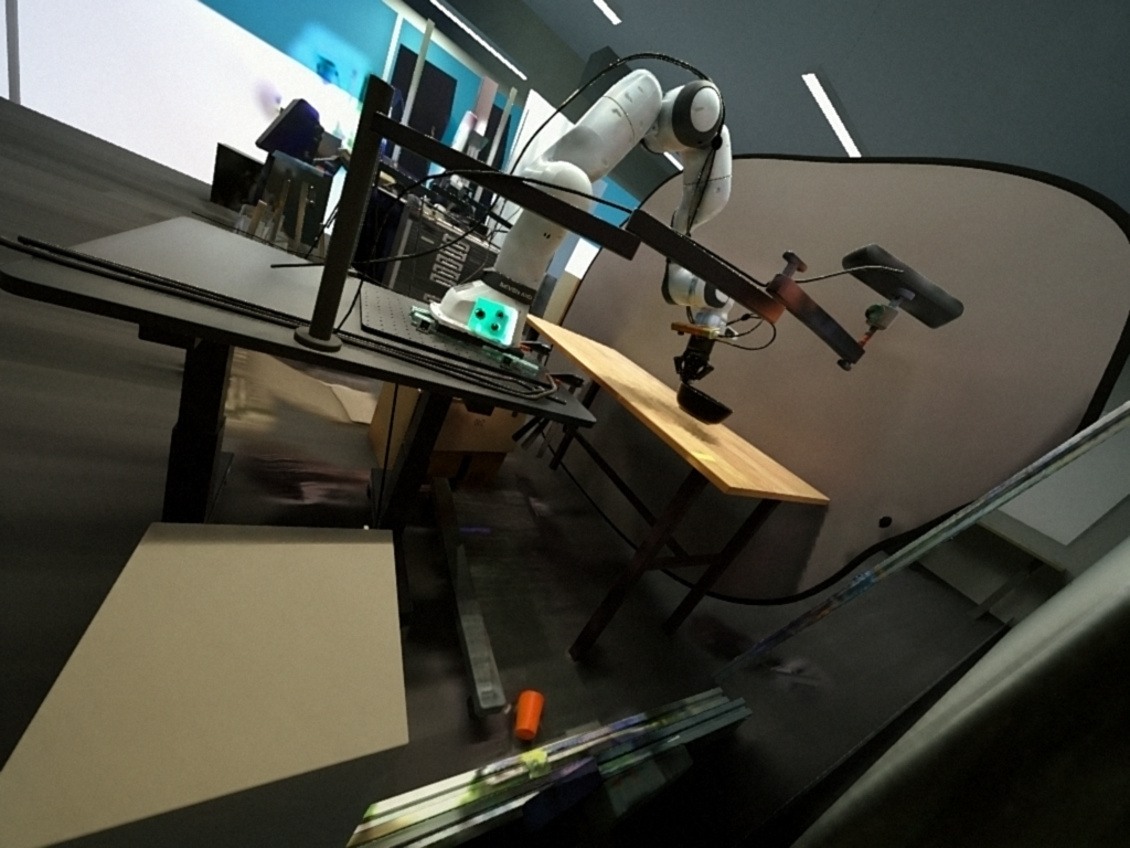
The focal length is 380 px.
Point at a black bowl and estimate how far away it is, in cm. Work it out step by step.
Location: (688, 396)
Edges: (677, 393), (724, 420)
Span in the image = sqrt((724 - 677)**2 + (420 - 393)**2) = 54 px
Physical span ~ 15.0 cm
Depth = focal length * physical span / span in the image = 380 * 15.0 / 54 = 105.6 cm
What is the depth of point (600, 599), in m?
1.404
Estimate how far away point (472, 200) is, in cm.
131.5
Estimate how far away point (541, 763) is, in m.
0.799
